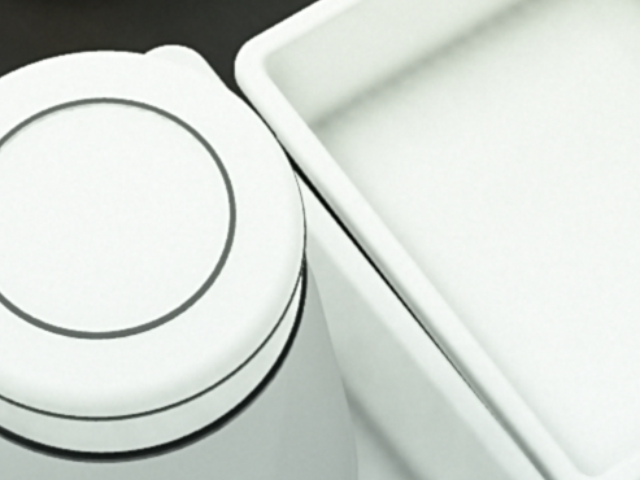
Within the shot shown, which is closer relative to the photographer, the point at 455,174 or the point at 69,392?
the point at 69,392

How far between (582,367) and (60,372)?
0.238 metres

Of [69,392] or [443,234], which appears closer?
[69,392]

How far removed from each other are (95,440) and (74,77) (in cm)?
8.8

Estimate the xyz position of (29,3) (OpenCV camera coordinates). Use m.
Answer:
(-0.099, -0.081, 0.727)

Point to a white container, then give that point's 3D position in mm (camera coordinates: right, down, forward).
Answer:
(30, 208), at (-67, -7, 496)

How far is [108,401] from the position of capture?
0.477m

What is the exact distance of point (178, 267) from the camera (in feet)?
1.609

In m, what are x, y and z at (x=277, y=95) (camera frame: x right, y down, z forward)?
(-0.013, -0.044, 0.656)

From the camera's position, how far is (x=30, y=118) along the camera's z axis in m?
0.506

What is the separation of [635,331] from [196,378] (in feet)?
0.766

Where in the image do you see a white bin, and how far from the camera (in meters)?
(565, 184), 0.699 meters

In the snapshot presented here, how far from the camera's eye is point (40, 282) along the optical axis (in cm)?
48.8

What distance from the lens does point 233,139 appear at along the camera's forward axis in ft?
1.661

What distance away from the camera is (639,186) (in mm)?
700

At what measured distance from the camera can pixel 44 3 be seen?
0.727 meters

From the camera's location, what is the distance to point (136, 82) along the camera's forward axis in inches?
20.19

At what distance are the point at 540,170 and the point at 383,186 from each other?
0.169 feet
